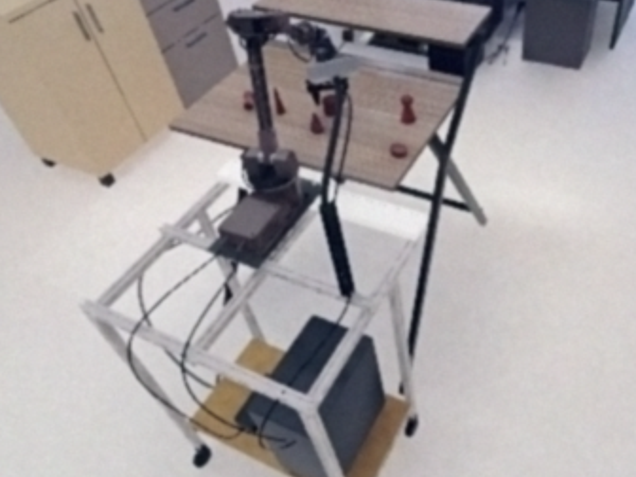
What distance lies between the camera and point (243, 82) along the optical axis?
1.599 meters

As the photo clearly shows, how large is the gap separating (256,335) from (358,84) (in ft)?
2.470

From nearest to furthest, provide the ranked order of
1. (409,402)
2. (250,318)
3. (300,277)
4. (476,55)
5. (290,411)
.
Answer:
(300,277) < (290,411) < (476,55) < (409,402) < (250,318)

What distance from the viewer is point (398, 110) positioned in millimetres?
1400

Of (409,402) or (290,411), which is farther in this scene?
(409,402)

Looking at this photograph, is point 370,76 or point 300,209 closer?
point 300,209

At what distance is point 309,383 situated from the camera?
122.5 centimetres

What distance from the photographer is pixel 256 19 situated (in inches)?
40.63

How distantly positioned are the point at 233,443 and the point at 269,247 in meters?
0.601

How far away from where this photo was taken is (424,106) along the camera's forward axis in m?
1.393

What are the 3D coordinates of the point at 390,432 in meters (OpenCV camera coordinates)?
(0.180, 0.478, 1.428)

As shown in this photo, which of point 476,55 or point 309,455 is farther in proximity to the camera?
point 476,55

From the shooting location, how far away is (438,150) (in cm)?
139.0

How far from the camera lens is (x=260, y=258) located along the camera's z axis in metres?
1.153

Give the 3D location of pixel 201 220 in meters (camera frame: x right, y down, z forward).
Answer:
(-0.254, -0.041, 1.349)

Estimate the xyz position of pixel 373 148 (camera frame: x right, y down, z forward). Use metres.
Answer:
(0.127, -0.207, 1.316)

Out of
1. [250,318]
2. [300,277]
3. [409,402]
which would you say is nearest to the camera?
[300,277]

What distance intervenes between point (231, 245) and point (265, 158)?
183mm

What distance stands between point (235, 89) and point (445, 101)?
0.563 metres

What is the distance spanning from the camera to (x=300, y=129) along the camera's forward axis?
1412 millimetres

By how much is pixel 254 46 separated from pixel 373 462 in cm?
97.0

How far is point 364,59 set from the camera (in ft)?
5.172

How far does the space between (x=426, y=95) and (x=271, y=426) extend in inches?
33.55
